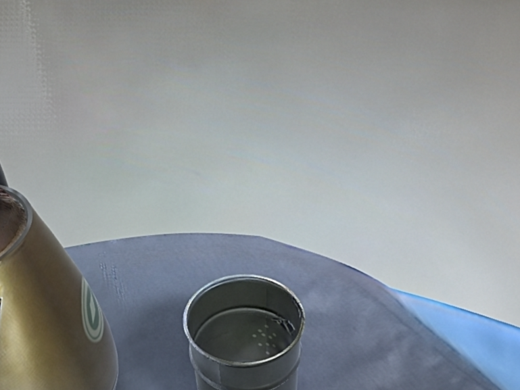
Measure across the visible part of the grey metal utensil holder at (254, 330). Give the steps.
Real size ≈ 7.9 cm
Opposite edges: (190, 357), (300, 357)
Size in pixels = 300 − 190 = 110 px
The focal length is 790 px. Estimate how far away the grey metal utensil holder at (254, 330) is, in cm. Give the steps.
Distance = focal length × real size / size in pixels = 790 × 7.9 / 110 = 56.7 cm
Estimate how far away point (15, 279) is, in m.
0.51
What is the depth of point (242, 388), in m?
0.55
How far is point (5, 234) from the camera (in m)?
0.50
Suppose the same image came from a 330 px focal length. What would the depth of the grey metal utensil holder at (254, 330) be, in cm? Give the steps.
Distance = focal length × real size / size in pixels = 330 × 7.9 / 110 = 23.7 cm
